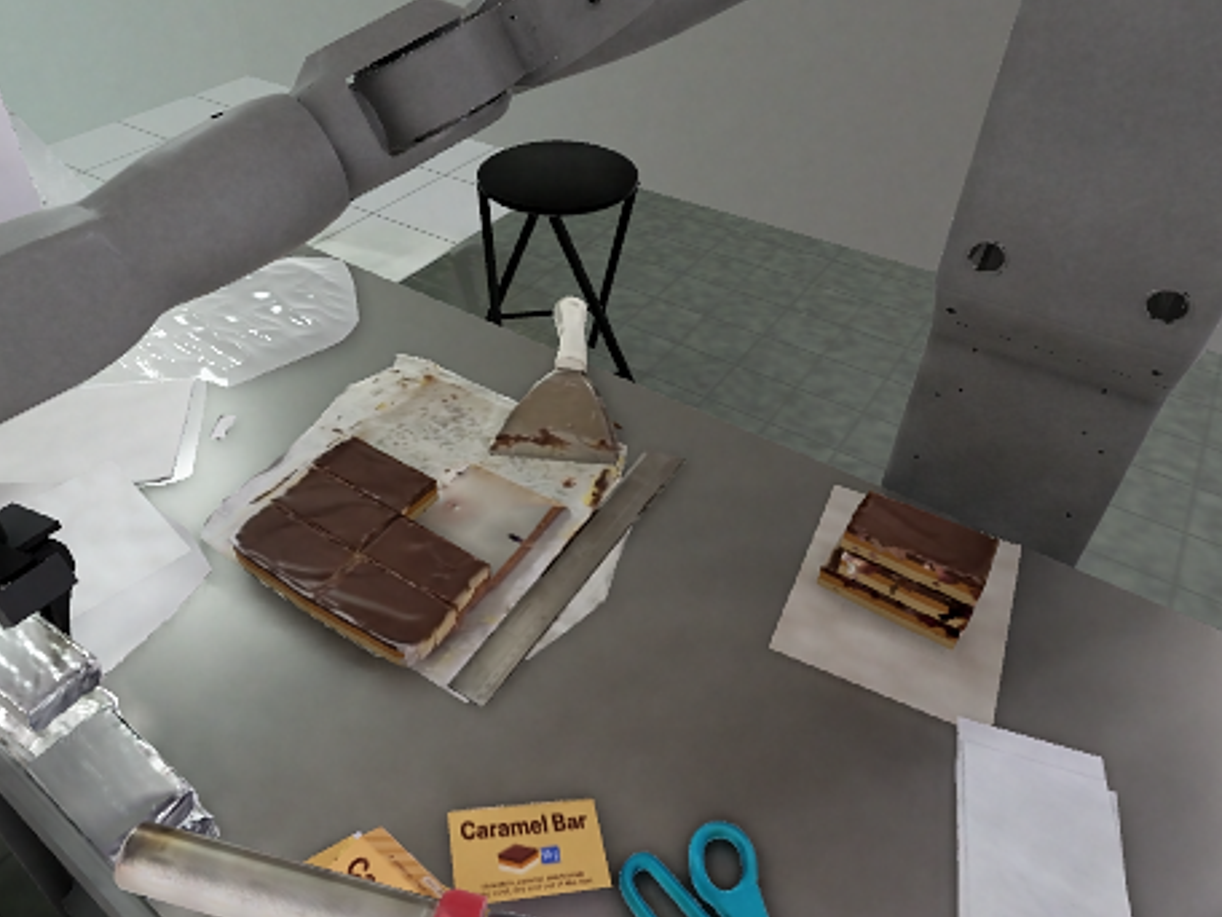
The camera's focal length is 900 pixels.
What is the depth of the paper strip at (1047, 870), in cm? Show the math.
True size ≈ 10.1 cm
Opposite edges: (959, 872), (1122, 870)
Apparent size = √((1122 - 959)² + (872 - 870)²) = 163 px
Depth = focal length × true size / apparent size = 900 × 10.1 / 163 = 55.8 cm
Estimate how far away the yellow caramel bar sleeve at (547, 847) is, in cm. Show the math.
True size ≈ 9.1 cm
Opposite edges: (453, 858), (602, 842)
Apparent size = √((602 - 453)² + (858 - 842)²) = 150 px
Depth = focal length × true size / apparent size = 900 × 9.1 / 150 = 54.6 cm
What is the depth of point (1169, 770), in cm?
60.8
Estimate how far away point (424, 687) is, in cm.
66.7
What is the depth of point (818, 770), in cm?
61.2
